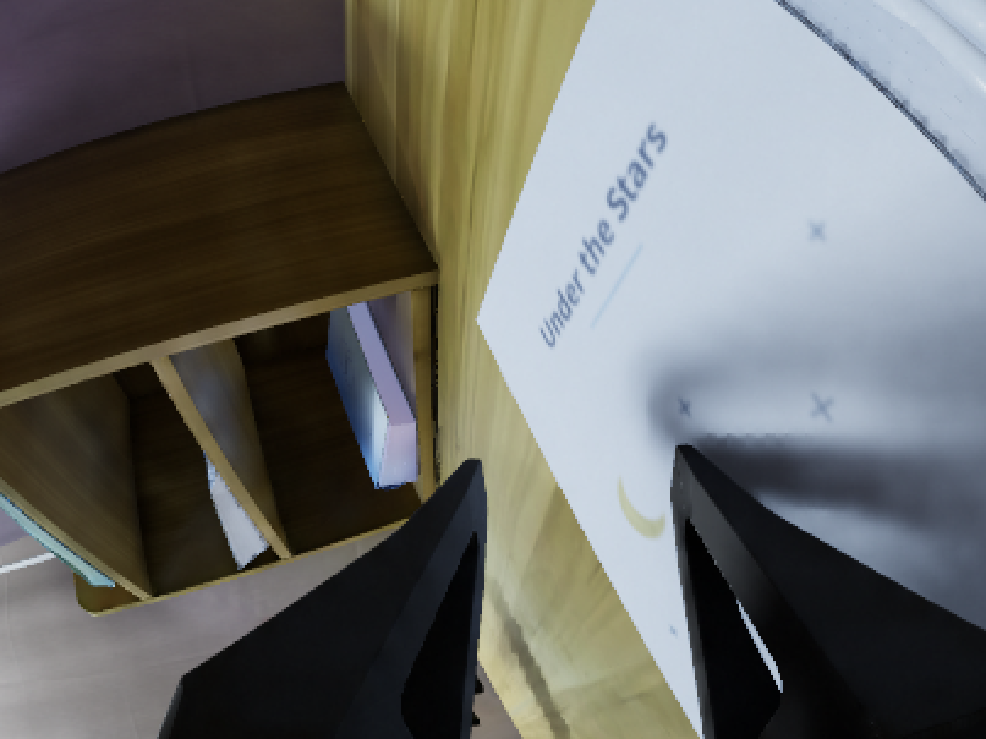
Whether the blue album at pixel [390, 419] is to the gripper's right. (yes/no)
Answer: No
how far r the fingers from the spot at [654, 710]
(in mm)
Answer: Estimated at 193 millimeters.
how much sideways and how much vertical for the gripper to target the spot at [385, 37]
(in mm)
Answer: Shift it 111 millimeters left and 90 millimeters up.
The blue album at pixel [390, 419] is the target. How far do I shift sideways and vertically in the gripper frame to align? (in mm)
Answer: It's 130 millimeters left and 171 millimeters down.
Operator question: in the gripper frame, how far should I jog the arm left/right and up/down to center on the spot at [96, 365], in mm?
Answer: It's 245 millimeters left and 45 millimeters down.
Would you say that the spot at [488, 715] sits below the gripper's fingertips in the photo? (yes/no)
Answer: Yes.
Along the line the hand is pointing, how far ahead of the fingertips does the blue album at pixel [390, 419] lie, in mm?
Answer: Around 240 millimeters forward.
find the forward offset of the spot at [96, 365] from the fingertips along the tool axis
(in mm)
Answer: About 108 millimeters, forward only.
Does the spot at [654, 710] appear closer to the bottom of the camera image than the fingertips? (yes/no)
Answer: Yes.
